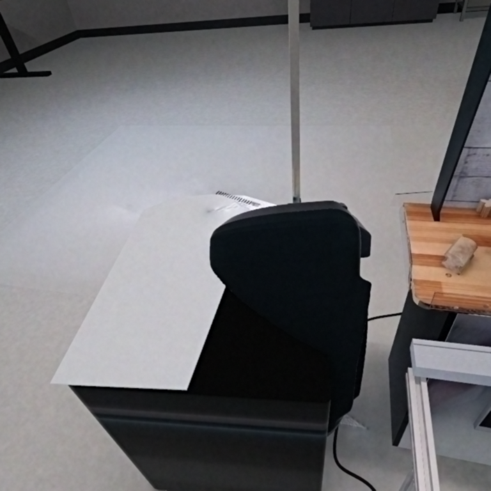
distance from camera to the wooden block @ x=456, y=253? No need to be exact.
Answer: The wooden block @ x=456, y=253 sits 56 centimeters from the camera.
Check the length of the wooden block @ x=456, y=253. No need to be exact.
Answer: End to end, the wooden block @ x=456, y=253 spans about 6 centimeters.
